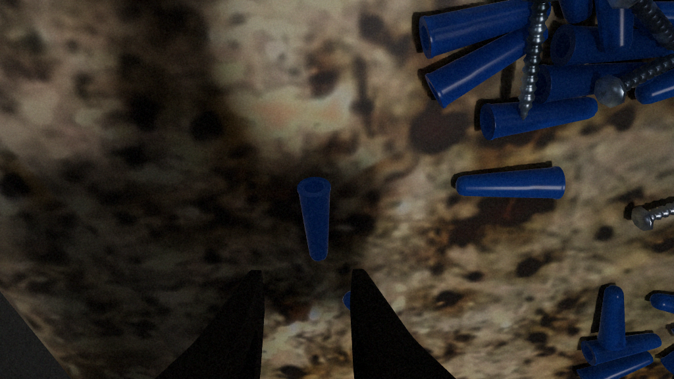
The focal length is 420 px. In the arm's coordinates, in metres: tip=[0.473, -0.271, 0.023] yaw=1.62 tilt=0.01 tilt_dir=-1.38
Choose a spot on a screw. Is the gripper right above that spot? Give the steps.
Screw: at (538, 9)
Spot straight below the gripper: (308, 243)
Gap right in the image ≈ 0.048 m
Gap up in the image ≈ 0.069 m
Image right, in the arm's axes = (cos(yaw), sin(yaw)) = (cos(1.62), sin(1.62)) = (-0.049, 0.999)
Image up, in the arm's axes = (-sin(yaw), cos(yaw)) = (-0.999, -0.049)
Move = gap right × image right + gap up × image up = 0.048 × (-0.049, 0.999) + 0.069 × (-0.999, -0.049) = (-0.071, 0.045) m
Target = tip + move = (0.473, -0.271) + (-0.071, 0.045) = (0.402, -0.226) m
Distance to move = √((-0.071)² + 0.045²) = 0.084 m
Lined up (within 0.02 m)? 0.084 ≥ 0.02, so no
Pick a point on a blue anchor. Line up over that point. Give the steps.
Blue anchor: at (315, 220)
Spot straight below the gripper: (308, 243)
Gap right in the image ≈ 0.002 m
Gap up in the image ≈ 0.012 m
Image right, in the arm's axes = (cos(yaw), sin(yaw)) = (cos(1.62), sin(1.62)) = (-0.049, 0.999)
Image up, in the arm's axes = (-sin(yaw), cos(yaw)) = (-0.999, -0.049)
Move = gap right × image right + gap up × image up = 0.002 × (-0.049, 0.999) + 0.012 × (-0.999, -0.049) = (-0.012, 0.001) m
Target = tip + move = (0.473, -0.271) + (-0.012, 0.001) = (0.461, -0.270) m
Distance to move = √((-0.012)² + 0.001²) = 0.012 m
Lined up already (within 0.02 m)? 0.012 < 0.02, so yes
